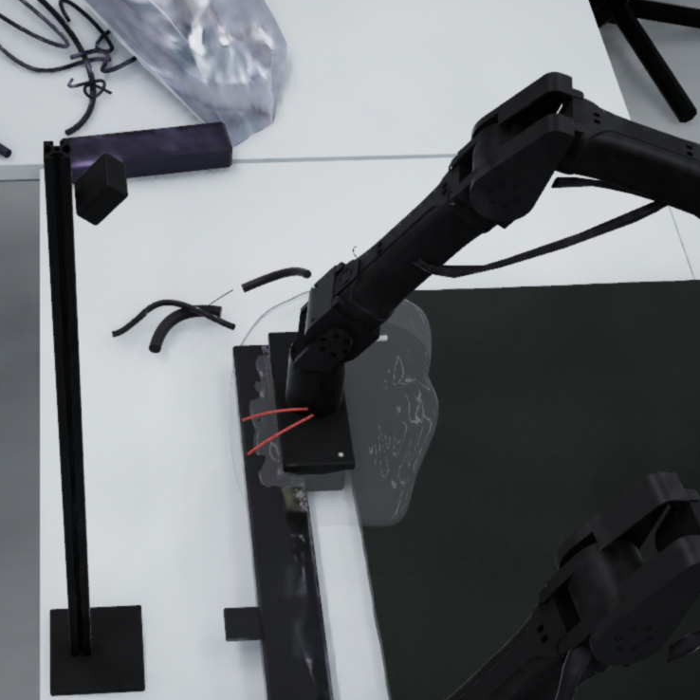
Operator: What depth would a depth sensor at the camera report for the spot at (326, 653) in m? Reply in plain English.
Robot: The spot at (326, 653) has a depth from the camera of 1.89 m.
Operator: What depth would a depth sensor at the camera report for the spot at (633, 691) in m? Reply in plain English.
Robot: The spot at (633, 691) has a depth from the camera of 1.90 m.
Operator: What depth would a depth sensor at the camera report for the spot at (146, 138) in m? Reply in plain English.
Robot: The spot at (146, 138) has a depth from the camera of 2.42 m.
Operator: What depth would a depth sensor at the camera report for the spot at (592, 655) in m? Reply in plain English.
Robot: The spot at (592, 655) has a depth from the camera of 1.48 m.
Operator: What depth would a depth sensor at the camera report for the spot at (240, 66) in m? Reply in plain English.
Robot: The spot at (240, 66) has a depth from the camera of 2.51 m.
